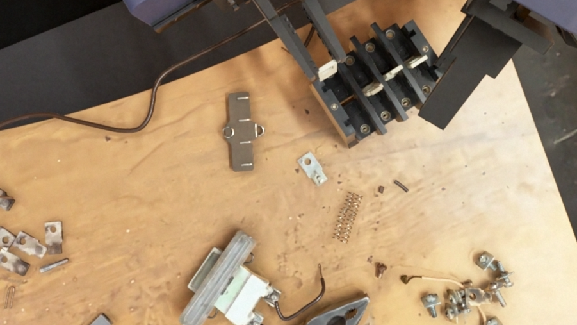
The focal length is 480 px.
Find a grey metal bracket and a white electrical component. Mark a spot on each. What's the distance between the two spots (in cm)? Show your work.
Grey metal bracket: pixel (234, 133), depth ~ 37.0 cm
White electrical component: pixel (229, 285), depth ~ 34.8 cm
Gap in the image plane ~ 11.0 cm
Depth gap = 37.0 - 34.8 = 2.2 cm
Straight-line distance = sqrt(gap in the image plane**2 + depth gap**2) = sqrt(11.0**2 + 2.2**2) = 11.2 cm
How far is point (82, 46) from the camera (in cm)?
66.8
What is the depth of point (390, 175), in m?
0.38
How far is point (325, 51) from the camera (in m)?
0.38
